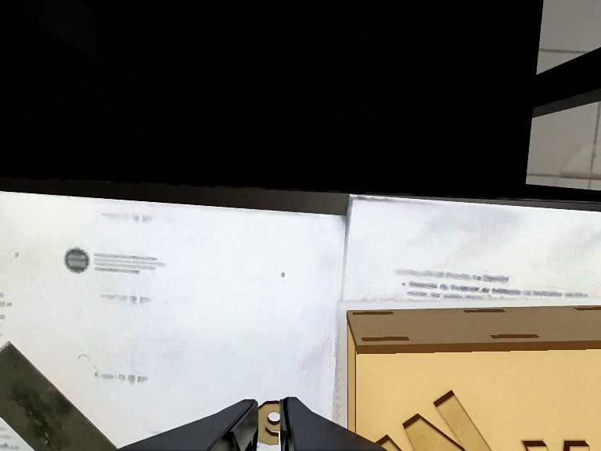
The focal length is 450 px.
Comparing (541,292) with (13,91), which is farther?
(13,91)

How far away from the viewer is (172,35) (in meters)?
0.453

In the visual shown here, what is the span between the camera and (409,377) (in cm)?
13.9

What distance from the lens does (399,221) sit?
162mm

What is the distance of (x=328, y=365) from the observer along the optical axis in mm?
168

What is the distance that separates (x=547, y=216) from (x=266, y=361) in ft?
0.381

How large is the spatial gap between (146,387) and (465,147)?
40.3 cm

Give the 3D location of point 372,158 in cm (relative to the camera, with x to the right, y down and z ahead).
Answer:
(7.5, -7.0, 46.7)

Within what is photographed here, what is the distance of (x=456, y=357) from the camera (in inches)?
5.44

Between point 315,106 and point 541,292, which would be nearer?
point 541,292

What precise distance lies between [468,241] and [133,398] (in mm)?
139

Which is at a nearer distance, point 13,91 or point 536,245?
point 536,245

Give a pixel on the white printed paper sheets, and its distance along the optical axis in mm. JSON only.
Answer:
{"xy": [480, 267], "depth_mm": 164}

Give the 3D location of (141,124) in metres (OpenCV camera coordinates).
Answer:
(-0.165, -0.105, 0.462)

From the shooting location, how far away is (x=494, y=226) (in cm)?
16.2

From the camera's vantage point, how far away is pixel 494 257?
163mm

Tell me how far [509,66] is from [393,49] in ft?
0.398

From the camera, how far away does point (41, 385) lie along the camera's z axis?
16.7cm
